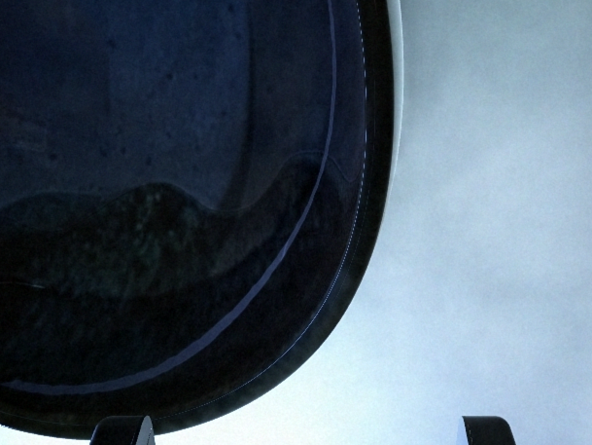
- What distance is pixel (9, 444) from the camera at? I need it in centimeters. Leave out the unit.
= 31.8
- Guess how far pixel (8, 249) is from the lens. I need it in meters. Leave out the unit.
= 0.202
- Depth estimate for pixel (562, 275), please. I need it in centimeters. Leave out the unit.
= 17.0
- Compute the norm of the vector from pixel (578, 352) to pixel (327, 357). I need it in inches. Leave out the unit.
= 2.9
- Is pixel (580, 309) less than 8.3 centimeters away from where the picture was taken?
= nope
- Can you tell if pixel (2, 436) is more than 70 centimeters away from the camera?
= nope
